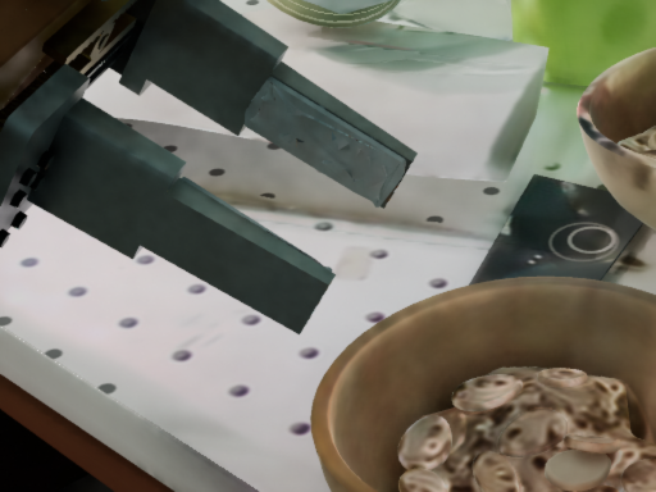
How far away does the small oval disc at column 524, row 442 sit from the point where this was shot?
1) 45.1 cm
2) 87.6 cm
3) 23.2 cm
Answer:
1
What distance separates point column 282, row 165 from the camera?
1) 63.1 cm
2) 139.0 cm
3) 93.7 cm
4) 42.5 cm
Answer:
1
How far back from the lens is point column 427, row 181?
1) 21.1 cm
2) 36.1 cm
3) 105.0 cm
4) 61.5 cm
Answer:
4
